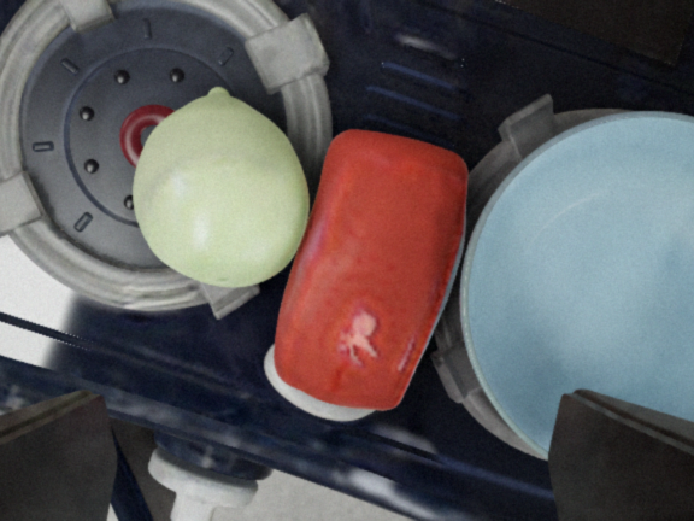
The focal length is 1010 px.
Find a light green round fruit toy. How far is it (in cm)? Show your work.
Location: (248, 180)
Endpoints: (145, 143), (298, 246)
Span in pixels = √((298 − 145)² + (246 − 143)²) = 184 px
Physical span ≈ 3.6 cm
Distance = focal length × physical span ÷ span in pixels = 1010 × 3.6 ÷ 184 = 19.8 cm
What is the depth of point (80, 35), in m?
0.22
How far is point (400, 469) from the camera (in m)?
0.23
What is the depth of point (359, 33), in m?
0.23
